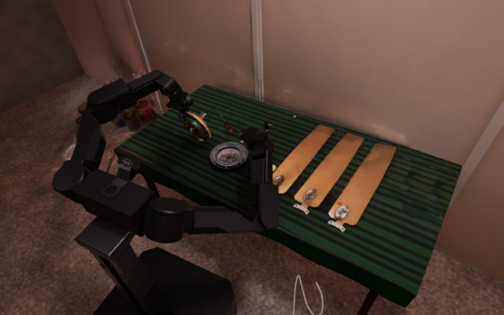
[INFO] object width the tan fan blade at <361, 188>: 0.4ft
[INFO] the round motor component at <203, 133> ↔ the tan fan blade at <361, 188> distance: 2.6ft
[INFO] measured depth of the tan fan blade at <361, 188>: 4.7ft
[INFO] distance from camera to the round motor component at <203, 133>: 5.0ft
